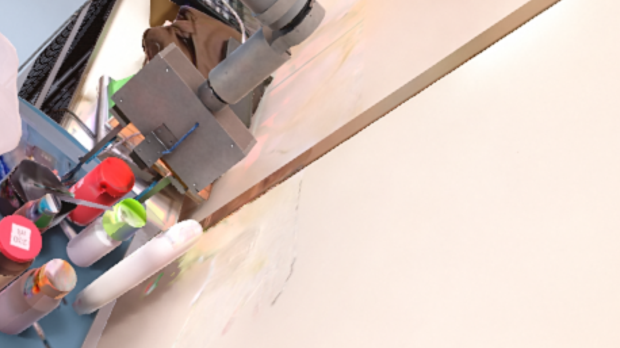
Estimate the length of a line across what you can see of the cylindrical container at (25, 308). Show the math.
Real span ≈ 4.7 cm
Opposite edges: (8, 286), (35, 322)
Span in the image = √((35 - 8)² + (322 - 286)²) = 45 px
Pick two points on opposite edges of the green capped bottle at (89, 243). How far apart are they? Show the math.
Real span ≈ 3.8 cm
Opposite edges: (81, 231), (100, 257)
Span in the image = √((100 - 81)² + (257 - 231)²) = 32 px
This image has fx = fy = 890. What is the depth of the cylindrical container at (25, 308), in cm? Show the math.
Distance = focal length · real span / span in the image = 890 · 4.7 / 45 = 93.0 cm
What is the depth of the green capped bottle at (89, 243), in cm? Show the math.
Distance = focal length · real span / span in the image = 890 · 3.8 / 32 = 105.7 cm
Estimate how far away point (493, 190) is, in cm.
63.8
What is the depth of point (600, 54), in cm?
64.0
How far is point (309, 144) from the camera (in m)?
1.171
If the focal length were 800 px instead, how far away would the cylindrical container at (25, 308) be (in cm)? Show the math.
Distance = focal length · real span / span in the image = 800 · 4.7 / 45 = 83.6 cm
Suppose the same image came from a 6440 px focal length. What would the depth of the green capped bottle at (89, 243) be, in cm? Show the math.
Distance = focal length · real span / span in the image = 6440 · 3.8 / 32 = 764.8 cm
